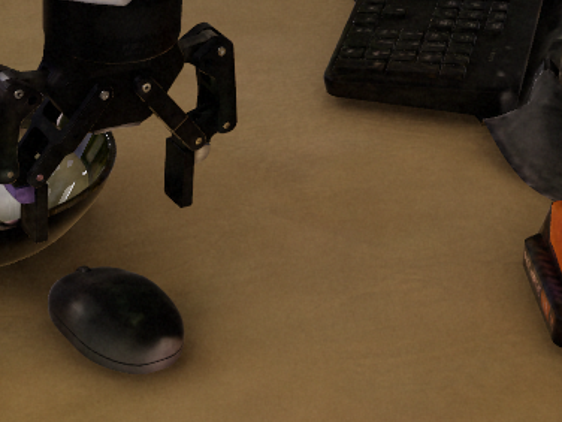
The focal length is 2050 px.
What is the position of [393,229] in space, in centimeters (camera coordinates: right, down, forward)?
(7.2, 1.2, 131.8)

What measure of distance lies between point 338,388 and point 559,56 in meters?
0.437

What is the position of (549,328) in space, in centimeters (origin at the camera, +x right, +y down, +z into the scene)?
(15.8, 6.9, 121.2)

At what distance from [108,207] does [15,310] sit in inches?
5.35

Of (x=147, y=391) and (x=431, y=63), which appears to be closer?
(x=147, y=391)

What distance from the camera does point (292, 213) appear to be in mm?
1330

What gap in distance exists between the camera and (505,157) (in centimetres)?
139.6

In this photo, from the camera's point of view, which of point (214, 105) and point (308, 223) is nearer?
point (214, 105)

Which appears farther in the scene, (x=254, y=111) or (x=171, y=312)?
(x=254, y=111)

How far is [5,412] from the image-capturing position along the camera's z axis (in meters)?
1.124

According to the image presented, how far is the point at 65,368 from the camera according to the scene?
3.816 ft

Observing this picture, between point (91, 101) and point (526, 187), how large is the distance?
386mm

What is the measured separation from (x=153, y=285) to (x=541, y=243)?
0.817 ft

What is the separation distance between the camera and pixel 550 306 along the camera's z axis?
120.9cm

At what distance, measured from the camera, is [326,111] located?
145.9 cm

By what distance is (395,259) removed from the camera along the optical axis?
1.285 metres

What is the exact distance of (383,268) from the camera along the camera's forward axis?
1.275 metres
